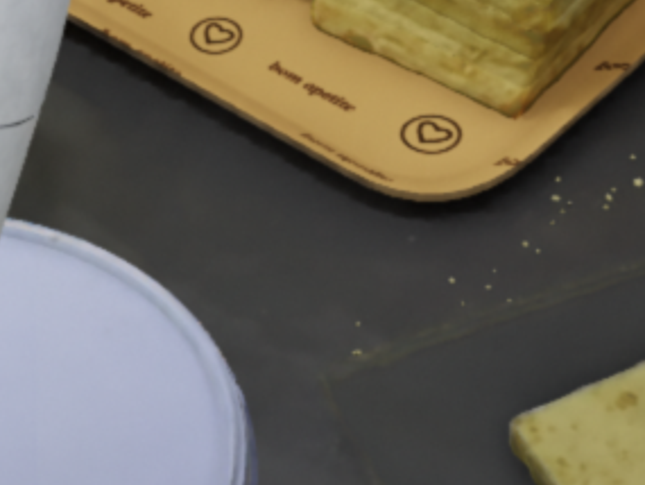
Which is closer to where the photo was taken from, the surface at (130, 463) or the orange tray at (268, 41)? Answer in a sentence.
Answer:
Looking at the surface at (130, 463) and the orange tray at (268, 41), the camera sits closer to the surface at (130, 463).
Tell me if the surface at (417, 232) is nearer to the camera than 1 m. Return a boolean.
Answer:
False
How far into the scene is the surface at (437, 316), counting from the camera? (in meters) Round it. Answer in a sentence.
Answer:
Relative to the camera, the surface at (437, 316) sits at a depth of 1.9 m.
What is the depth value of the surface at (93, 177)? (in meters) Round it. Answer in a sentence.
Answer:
In this image, the depth of the surface at (93, 177) is roughly 2.0 m.
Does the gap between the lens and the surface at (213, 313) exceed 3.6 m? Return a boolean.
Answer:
False
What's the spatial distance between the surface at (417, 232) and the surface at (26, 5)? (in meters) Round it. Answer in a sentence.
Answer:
The surface at (26, 5) lies at a distance from the surface at (417, 232) of about 0.7 m.
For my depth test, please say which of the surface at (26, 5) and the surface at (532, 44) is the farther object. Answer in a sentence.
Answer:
Of the surface at (26, 5) and the surface at (532, 44), the more remote from the camera is the surface at (532, 44).
